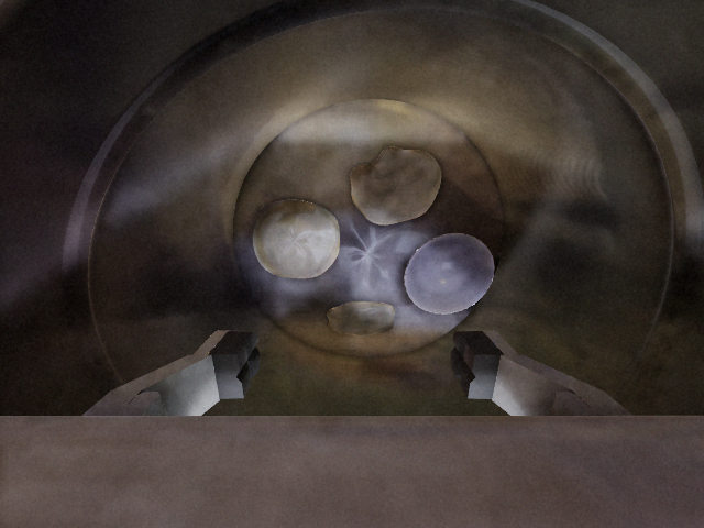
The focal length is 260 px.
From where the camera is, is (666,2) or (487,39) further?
(487,39)

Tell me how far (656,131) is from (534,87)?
8.2cm

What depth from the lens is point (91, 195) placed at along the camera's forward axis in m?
0.157

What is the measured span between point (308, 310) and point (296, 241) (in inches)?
5.75

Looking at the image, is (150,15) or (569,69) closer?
(150,15)

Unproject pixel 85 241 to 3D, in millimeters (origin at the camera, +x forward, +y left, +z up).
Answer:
(170, 175, 15)

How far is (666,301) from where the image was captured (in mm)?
209

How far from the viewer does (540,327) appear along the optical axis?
1.158ft

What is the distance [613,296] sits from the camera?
0.260 metres

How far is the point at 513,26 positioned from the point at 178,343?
0.402 m

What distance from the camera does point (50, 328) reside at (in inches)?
6.80

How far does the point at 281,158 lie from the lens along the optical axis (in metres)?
0.398

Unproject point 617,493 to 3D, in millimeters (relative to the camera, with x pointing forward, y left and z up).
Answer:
(38, -39, -33)

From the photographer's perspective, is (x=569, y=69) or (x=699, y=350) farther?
(x=699, y=350)

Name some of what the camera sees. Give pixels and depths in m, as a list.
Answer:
- pale rounded slab [309, 226]: 0.422 m
- flat irregular slab [394, 178]: 0.392 m

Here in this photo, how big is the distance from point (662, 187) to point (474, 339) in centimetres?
21.4

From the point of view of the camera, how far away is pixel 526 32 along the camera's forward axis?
0.477 ft

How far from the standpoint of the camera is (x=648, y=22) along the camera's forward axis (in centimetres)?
11.2
